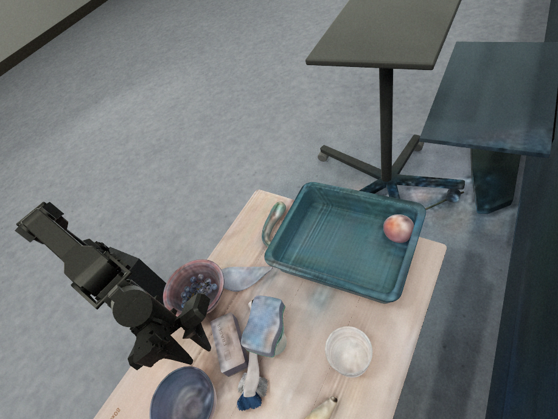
Give an estimate of the distance between the kitchen sponge seen at column 257, row 335 and the rectangular block seen at column 231, row 363. ~11.6 centimetres
Give an estimate of the distance between the green tray seen at column 322, row 232 and point column 352, row 366. ~35.4 centimetres
Give an estimate of the distance between the whitish round container seen at column 342, row 355 and the dark bowl seen at column 191, row 392. ~35.0 centimetres
Give an estimate of the distance between point column 395, row 382 and the yellow banana seen at column 316, row 418. ~17.7 centimetres
Give an estimate of the distance between point column 102, row 261 and the grapes seen at column 201, row 287. ~37.4 centimetres
Give an estimate of the distance between point column 62, row 233 and point column 408, row 65. ~87.7 centimetres
